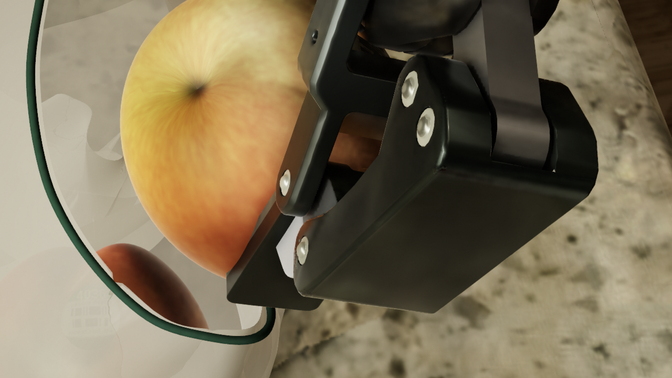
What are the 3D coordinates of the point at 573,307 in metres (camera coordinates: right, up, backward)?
(0.080, -0.040, -0.449)

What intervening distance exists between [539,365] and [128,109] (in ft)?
0.668

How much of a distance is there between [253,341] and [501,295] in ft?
0.409

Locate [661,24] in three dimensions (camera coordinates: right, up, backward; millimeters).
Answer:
(396, 200, -1623)

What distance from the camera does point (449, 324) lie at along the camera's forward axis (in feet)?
1.454

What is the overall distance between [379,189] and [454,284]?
0.030 m

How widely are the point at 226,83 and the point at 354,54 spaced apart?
0.038 m

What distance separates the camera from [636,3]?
163.6 cm

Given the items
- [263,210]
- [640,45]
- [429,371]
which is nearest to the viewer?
[263,210]

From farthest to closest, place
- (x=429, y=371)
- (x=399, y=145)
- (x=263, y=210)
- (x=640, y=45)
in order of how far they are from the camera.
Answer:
(x=640, y=45) → (x=429, y=371) → (x=263, y=210) → (x=399, y=145)

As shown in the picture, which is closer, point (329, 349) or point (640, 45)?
point (329, 349)

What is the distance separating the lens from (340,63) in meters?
0.235

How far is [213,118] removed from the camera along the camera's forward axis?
0.272 meters

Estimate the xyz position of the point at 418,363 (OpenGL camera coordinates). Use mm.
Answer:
(27, -57, -436)

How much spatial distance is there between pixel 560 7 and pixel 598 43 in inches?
0.82

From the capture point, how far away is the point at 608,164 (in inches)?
18.70

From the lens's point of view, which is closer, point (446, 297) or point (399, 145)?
point (399, 145)

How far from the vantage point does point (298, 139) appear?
0.817 feet

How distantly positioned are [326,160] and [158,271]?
0.155m

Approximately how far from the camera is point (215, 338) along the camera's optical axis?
346mm

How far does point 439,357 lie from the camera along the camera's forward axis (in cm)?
43.8

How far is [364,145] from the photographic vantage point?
0.280 meters

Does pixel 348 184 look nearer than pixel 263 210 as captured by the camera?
Yes
